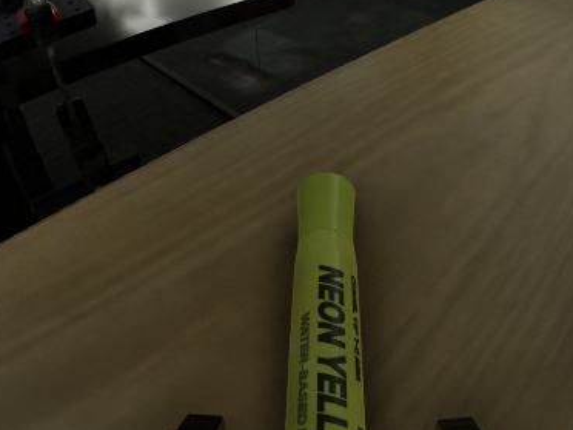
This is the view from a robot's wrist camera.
Operator: I'd like the distance from the camera to the highlighter at (319, 413). I need it in centimeters. Roughly is fine.
Robot: About 9cm
Operator: I'd like the distance from the camera to the surface at (335, 268). I need it in centimeters. Roughly is fine.
Robot: About 12cm
Operator: I'd like the distance from the camera to the surface at (428, 88). I need it in centimeters. Roughly is fine.
Robot: About 21cm
Operator: I'd like the distance from the camera to the surface at (318, 427). I need it in centimeters. Roughly is fine.
Robot: About 9cm
Operator: I'd like the distance from the camera to the surface at (278, 309). I need it in centimeters. Roughly is fine.
Robot: About 13cm
Operator: I'd like the distance from the camera to the surface at (524, 45). I need it in centimeters. Roughly is fine.
Robot: About 24cm
